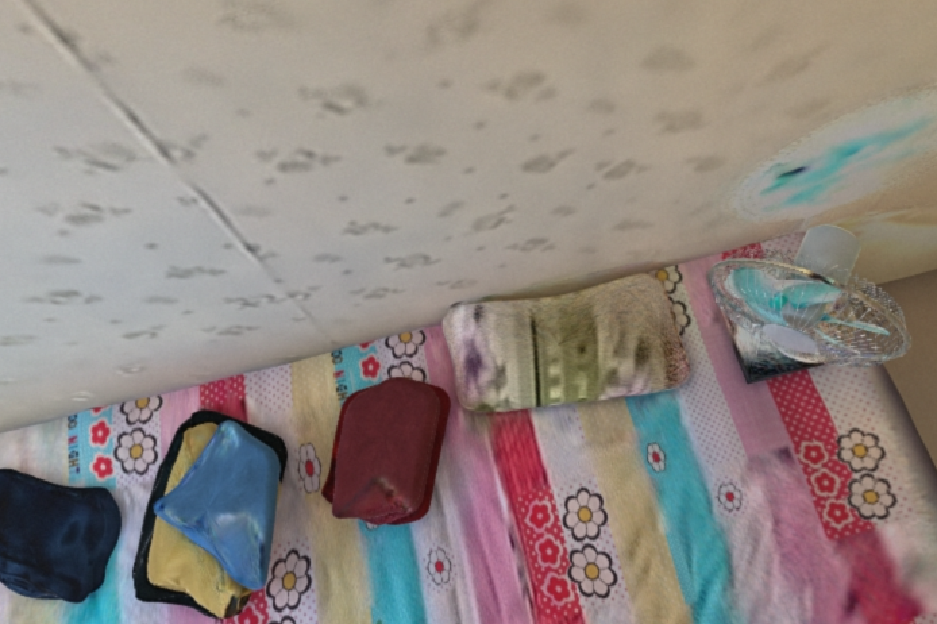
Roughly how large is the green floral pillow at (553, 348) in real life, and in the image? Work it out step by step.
Physical size ≈ 48.0 cm
Edge pixels: (453, 366), (676, 327)
Size in the image = √((676 - 453)² + (366 - 327)²) = 226 px
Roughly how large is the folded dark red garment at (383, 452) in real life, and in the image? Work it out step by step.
Physical size ≈ 28.6 cm
Edge pixels: (370, 523), (399, 377)
Size in the image = √((399 - 370)² + (523 - 377)²) = 149 px
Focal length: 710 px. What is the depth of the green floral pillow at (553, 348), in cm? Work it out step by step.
Distance from the camera = focal length × physical size / size in the image = 710 × 48.0 / 226 = 150.8 cm
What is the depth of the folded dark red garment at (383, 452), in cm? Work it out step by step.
Distance from the camera = focal length × physical size / size in the image = 710 × 28.6 / 149 = 136.3 cm
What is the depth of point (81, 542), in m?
1.418
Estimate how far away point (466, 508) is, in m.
1.443
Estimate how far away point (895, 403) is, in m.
1.429
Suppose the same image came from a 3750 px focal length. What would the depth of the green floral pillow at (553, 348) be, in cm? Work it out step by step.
Distance from the camera = focal length × physical size / size in the image = 3750 × 48.0 / 226 = 796.5 cm
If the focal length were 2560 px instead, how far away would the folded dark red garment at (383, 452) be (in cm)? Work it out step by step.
Distance from the camera = focal length × physical size / size in the image = 2560 × 28.6 / 149 = 491.4 cm
